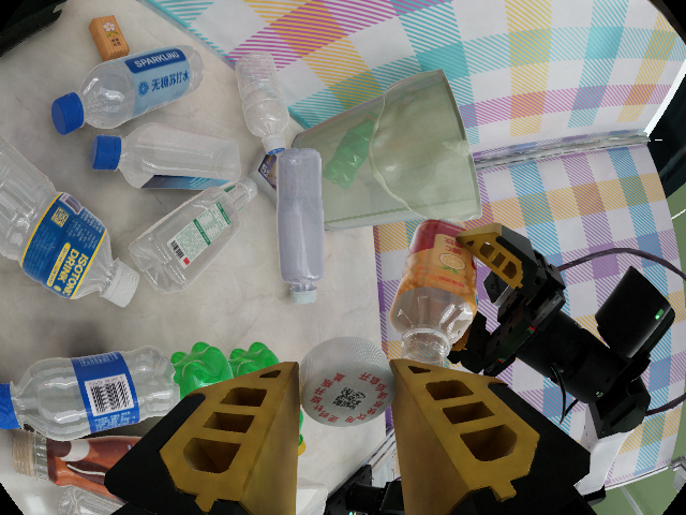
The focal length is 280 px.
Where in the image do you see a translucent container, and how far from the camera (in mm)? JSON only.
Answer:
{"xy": [426, 118], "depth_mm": 328}

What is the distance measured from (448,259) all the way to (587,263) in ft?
2.22

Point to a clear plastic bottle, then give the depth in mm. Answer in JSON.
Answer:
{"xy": [129, 388], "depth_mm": 139}

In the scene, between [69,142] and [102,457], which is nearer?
[102,457]

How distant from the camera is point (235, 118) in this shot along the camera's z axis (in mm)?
352

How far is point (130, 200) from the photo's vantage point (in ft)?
0.69

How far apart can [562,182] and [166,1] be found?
0.96 metres

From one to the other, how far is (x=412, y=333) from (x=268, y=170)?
314 mm

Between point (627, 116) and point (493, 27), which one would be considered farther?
point (627, 116)

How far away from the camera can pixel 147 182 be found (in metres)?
0.21

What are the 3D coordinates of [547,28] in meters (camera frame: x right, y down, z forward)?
(0.348, -0.390, 0.276)

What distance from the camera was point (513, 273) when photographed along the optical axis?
0.18m

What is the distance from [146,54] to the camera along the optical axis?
0.17 m

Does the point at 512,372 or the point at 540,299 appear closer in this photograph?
the point at 540,299

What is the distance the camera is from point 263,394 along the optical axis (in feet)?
0.23

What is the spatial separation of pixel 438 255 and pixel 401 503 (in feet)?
1.48

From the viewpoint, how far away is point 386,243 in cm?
84.4

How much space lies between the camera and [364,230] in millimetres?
723

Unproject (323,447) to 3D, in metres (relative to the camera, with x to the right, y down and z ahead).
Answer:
(-0.034, 0.326, 0.407)
